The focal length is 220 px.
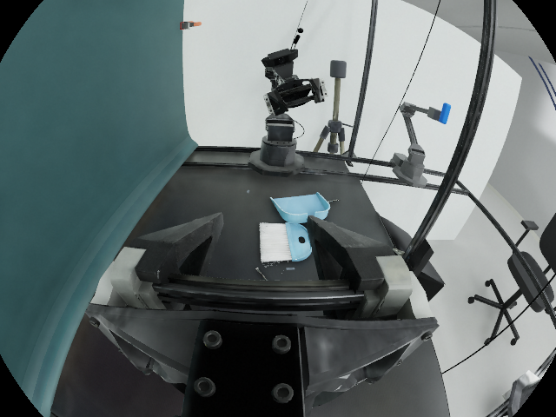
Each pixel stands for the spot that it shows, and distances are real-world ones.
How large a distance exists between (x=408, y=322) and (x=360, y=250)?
1.53 inches

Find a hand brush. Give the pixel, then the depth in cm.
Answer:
(284, 238), 51.0 cm

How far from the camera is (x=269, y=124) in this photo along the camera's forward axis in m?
0.708

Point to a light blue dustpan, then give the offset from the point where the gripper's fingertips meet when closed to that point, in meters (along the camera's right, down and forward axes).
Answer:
(293,208), offset (0.053, -0.011, 0.452)

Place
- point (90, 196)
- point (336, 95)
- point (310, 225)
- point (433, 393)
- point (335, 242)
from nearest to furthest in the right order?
1. point (335, 242)
2. point (310, 225)
3. point (433, 393)
4. point (90, 196)
5. point (336, 95)

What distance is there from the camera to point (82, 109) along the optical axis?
0.281 m

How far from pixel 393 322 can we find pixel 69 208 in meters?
0.509

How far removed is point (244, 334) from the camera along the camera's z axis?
1.96 inches

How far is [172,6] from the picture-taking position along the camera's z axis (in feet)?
1.494

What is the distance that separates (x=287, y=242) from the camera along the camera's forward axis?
498mm

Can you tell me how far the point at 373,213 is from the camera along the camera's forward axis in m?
0.625

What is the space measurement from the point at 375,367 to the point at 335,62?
948mm

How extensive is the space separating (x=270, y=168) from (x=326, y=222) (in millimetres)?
606

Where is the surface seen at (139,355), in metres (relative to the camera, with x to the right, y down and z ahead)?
(-0.056, 0.060, 0.061)

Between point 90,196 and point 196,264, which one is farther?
point 90,196

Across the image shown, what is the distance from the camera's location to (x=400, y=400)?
21.6cm

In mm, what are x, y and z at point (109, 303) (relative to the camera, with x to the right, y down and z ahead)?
(-73, 41, 67)

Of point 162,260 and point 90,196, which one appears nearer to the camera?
point 162,260

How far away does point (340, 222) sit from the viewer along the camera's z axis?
579mm
